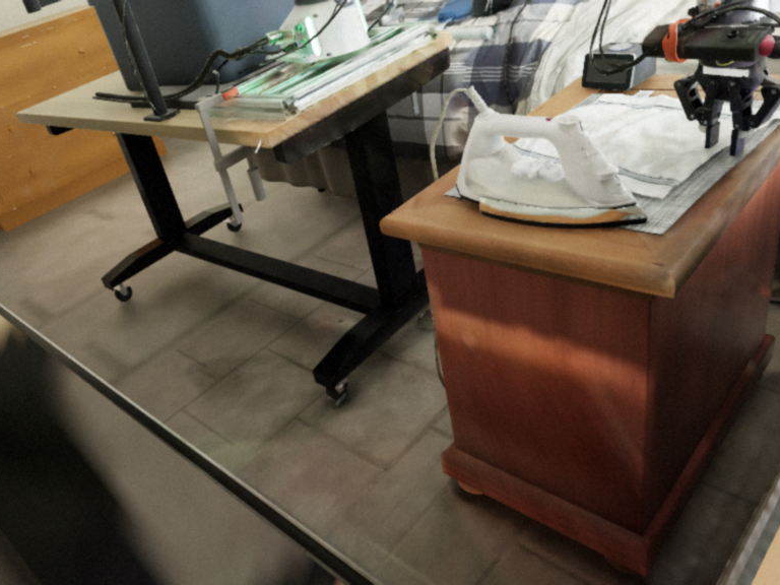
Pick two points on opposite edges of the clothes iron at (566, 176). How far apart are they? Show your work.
True size ≈ 22.7 cm
Opposite edges: (465, 146), (633, 196)
Size in the image = √((633 − 465)² + (196 − 146)²) = 175 px
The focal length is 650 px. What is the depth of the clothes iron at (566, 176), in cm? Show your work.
Depth = focal length × true size ÷ size in the image = 650 × 22.7 ÷ 175 = 84.3 cm
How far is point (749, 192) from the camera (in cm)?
81.6
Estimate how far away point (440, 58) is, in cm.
150.4
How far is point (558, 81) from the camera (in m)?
1.520
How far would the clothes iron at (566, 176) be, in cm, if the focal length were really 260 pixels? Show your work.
Depth = focal length × true size ÷ size in the image = 260 × 22.7 ÷ 175 = 33.7 cm
